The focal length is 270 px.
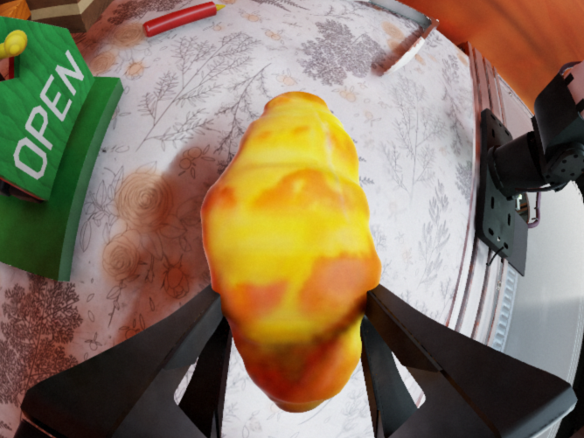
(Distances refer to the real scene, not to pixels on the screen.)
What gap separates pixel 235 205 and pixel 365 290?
48mm

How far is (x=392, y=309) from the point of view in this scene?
0.065m

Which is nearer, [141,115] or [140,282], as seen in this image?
[140,282]

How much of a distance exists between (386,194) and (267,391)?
0.181m

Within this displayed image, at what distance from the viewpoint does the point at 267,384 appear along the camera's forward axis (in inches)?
2.89

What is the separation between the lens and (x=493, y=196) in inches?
9.57

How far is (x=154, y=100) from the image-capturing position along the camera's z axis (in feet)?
0.574

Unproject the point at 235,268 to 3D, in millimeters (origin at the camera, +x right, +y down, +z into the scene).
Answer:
(-17, 15, 78)

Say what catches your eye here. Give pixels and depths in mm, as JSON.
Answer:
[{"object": "yellow fake bread", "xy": [268, 258], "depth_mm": 75}, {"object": "candle", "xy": [149, 31], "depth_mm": 175}, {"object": "sign", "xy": [24, 156], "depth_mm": 69}]

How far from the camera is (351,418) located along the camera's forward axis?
163 mm

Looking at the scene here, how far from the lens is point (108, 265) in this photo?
14.3 centimetres

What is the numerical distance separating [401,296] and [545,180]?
0.214 meters

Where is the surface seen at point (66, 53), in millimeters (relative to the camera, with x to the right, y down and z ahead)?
(-105, -75, 76)

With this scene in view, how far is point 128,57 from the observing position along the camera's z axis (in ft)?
0.577

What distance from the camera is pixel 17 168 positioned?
66 millimetres

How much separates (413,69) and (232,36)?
220mm

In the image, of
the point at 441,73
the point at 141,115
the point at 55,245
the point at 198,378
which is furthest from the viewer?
the point at 441,73

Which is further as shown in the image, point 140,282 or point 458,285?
point 458,285
